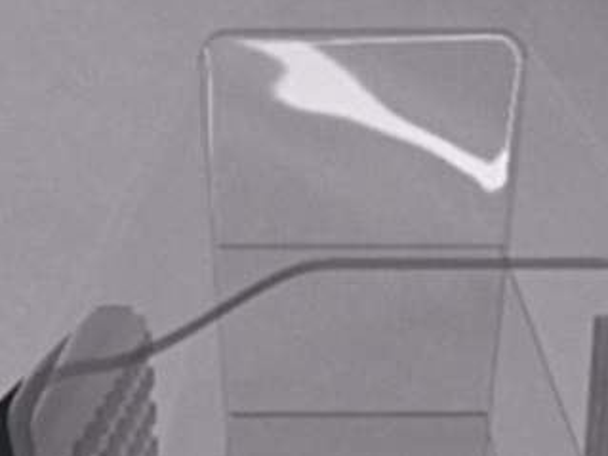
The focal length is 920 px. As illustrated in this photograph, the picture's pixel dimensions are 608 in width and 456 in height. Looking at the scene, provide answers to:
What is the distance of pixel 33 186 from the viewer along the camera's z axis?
0.725 feet

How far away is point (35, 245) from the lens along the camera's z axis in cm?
22.8

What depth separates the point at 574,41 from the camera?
19.9 cm

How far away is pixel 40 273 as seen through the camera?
0.760ft

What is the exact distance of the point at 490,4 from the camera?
196mm

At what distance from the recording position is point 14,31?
0.205 m

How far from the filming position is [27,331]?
23.9cm
